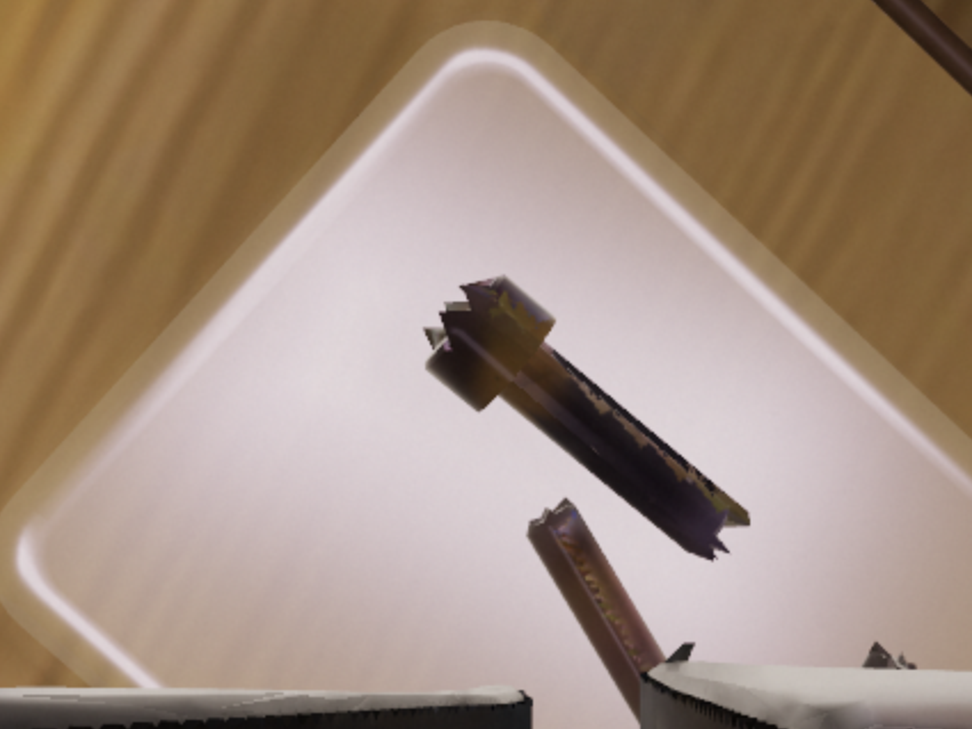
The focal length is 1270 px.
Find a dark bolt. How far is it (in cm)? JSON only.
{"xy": [483, 325], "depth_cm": 11.4}
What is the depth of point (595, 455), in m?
0.119
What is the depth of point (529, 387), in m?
0.117
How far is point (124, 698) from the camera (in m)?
0.025
